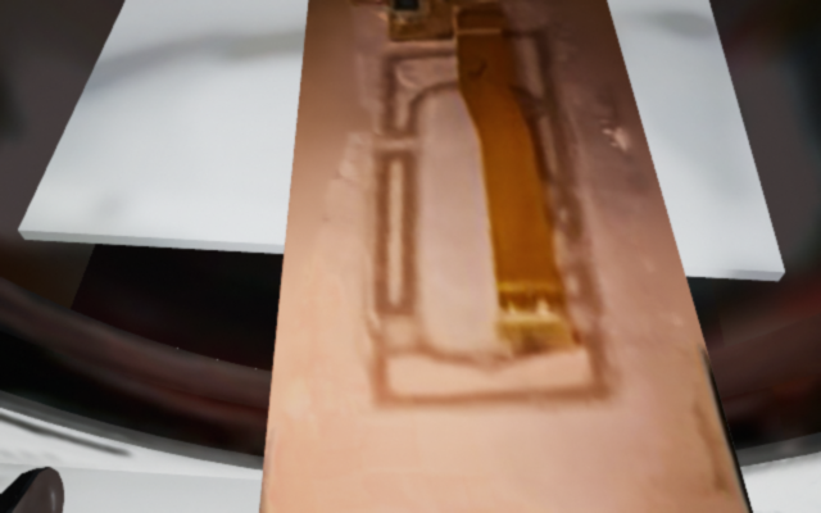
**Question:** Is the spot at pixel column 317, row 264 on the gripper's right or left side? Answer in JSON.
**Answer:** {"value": "left"}

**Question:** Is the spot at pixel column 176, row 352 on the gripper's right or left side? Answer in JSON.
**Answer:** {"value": "left"}

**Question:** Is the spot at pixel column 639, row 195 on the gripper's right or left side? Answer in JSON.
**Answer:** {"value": "right"}

